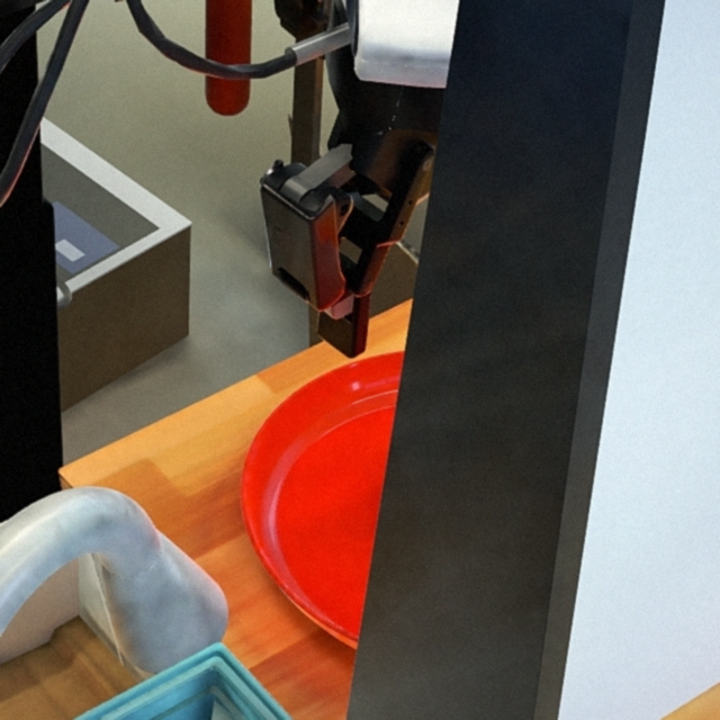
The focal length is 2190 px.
(1) Depth to pixel <259, 61>, please. Give it in cm. A rough figure will do. Say it as you would aloud.
Solution: two hundred sixteen centimetres
(2) Depth to the grey faucet spout located at <183, 612>, please. Give it in cm. A rough figure will do. Say it as you would aloud.
Solution: sixty-nine centimetres
(3) Depth to pixel <710, 700>, please. Give it in cm. A rough figure will do. Say it as you would aloud.
Solution: eighty-seven centimetres
(4) Depth to pixel <87, 360>, please. Give it in cm. A rough figure will do. Say it as you would aloud.
Solution: one hundred seventy-six centimetres
(5) Depth to pixel <412, 105>, please. Give it in cm. A rough figure will do. Say it as you would aloud.
Solution: eighty centimetres
(6) Depth to pixel <429, 695>, please. Give it in cm. A rough figure will do. Say it as you would aloud.
Solution: seventy-four centimetres
